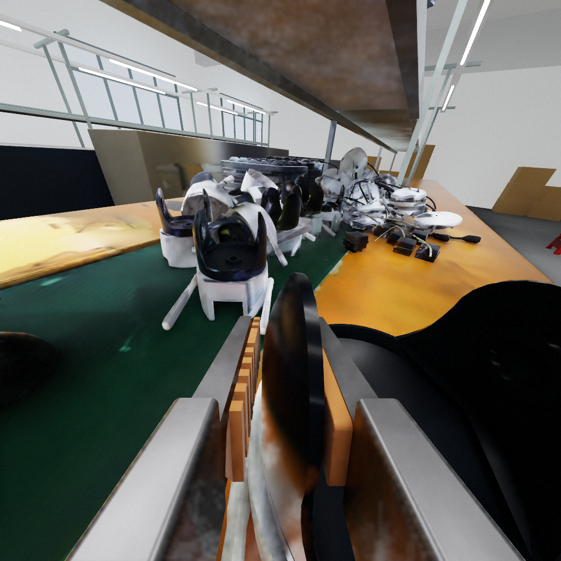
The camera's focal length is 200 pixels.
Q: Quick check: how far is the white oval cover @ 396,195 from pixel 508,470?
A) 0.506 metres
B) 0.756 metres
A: B
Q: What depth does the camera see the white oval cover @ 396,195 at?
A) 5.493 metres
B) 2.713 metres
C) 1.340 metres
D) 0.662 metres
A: D
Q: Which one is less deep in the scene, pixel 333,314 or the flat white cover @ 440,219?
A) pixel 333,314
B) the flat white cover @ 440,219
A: A
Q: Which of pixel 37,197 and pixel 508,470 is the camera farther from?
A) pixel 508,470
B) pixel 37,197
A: B
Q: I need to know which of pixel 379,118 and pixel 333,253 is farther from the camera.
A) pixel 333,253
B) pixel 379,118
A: B
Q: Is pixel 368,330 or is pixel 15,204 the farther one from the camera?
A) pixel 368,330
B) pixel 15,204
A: B
